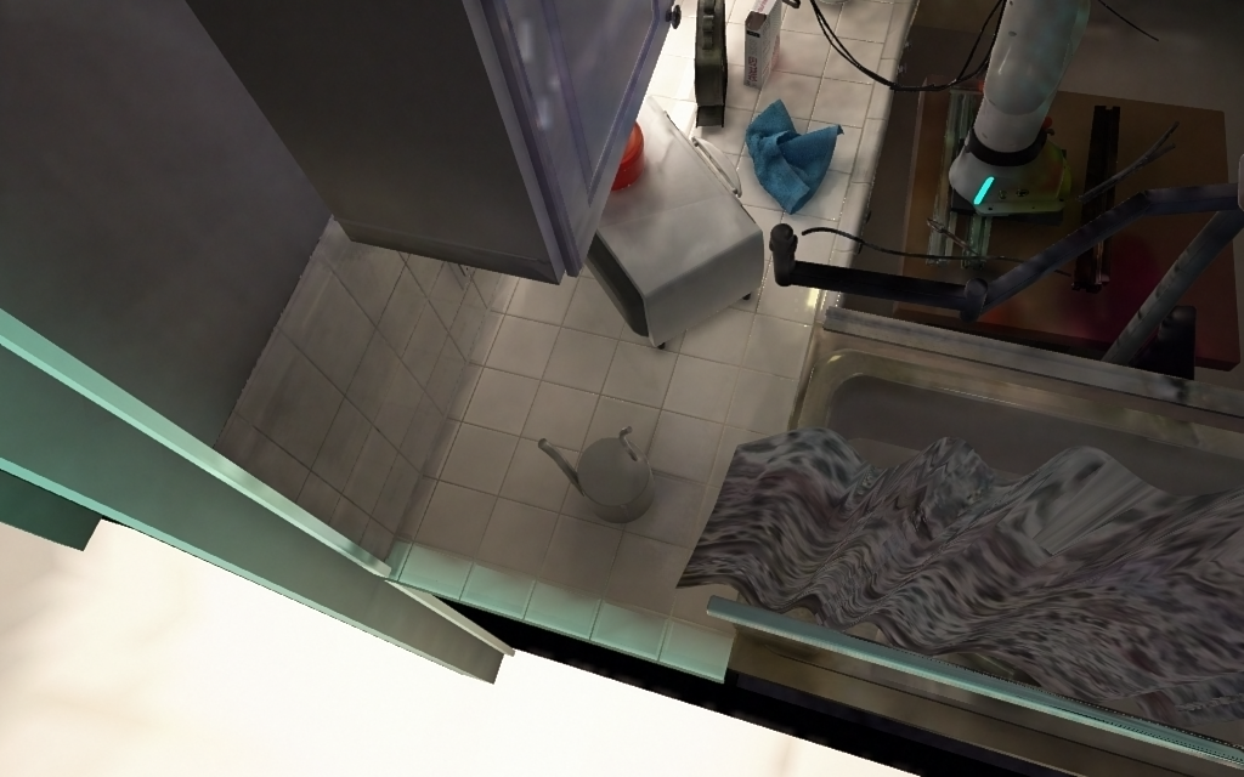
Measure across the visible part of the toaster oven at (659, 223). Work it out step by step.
Physical span ~ 29.2 cm
Endpoints: (591, 271), (736, 170)
Span in the image = sqrt((736 - 591)**2 + (271 - 170)**2) = 177 px
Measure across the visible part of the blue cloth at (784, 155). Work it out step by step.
Physical span ~ 16.5 cm
Endpoints: (746, 138), (825, 174)
Span in the image = sqrt((825 - 746)**2 + (174 - 138)**2) = 87 px
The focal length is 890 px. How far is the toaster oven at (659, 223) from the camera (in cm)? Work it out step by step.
Distance = focal length * physical span / span in the image = 890 * 29.2 / 177 = 146.8 cm
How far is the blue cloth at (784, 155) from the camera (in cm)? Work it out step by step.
Distance = focal length * physical span / span in the image = 890 * 16.5 / 87 = 168.8 cm
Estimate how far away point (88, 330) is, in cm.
79.9
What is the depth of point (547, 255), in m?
1.028
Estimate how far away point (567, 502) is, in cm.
148.0
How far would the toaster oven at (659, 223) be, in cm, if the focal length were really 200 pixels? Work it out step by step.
Distance = focal length * physical span / span in the image = 200 * 29.2 / 177 = 33.0 cm
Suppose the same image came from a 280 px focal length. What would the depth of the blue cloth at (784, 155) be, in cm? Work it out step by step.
Distance = focal length * physical span / span in the image = 280 * 16.5 / 87 = 53.1 cm
